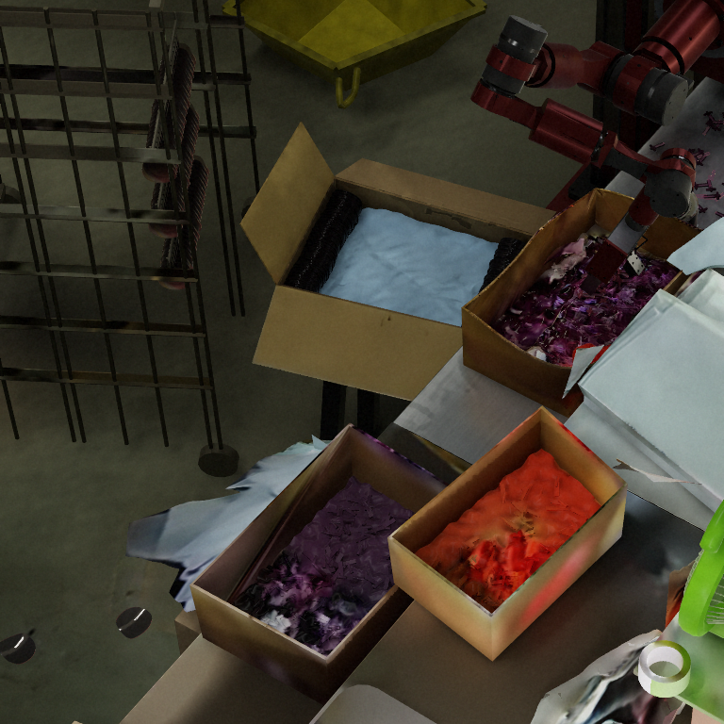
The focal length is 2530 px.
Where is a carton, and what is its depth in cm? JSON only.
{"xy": [406, 567], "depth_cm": 364.2}
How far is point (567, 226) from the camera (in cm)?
423.2
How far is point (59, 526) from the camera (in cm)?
496.5
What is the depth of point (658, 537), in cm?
374.9
